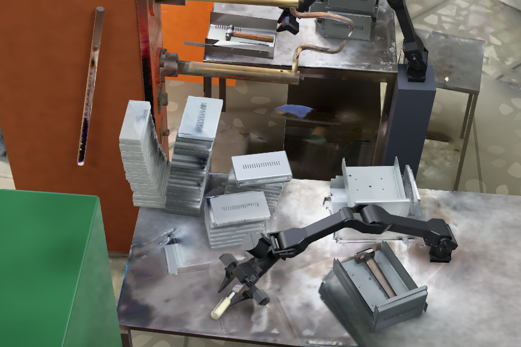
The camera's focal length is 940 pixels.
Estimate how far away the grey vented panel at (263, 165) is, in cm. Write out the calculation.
Physical size: about 17.4 cm
Edges: (233, 169), (288, 163)
Size in the image = sqrt((288 - 233)^2 + (169 - 163)^2) = 55 px
Depth = focal length * physical size / size in the image = 940 * 17.4 / 55 = 297.4 cm
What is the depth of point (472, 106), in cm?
384.5
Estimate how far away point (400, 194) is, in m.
3.02
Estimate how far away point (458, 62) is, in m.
3.89
